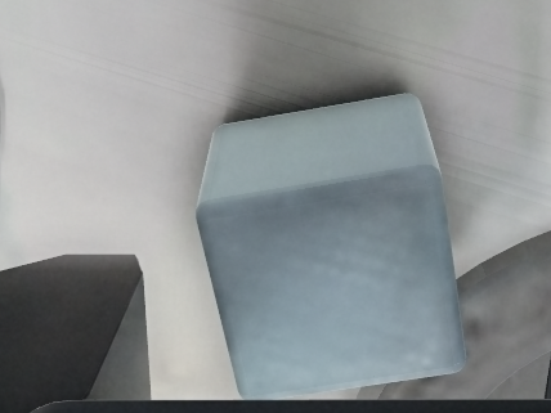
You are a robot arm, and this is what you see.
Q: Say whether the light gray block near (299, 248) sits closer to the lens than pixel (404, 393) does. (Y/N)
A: Y
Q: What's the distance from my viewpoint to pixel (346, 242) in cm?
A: 10.6
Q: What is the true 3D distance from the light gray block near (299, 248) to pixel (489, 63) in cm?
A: 3.5
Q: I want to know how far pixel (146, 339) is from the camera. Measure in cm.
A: 9.8
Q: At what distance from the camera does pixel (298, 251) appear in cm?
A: 10.7
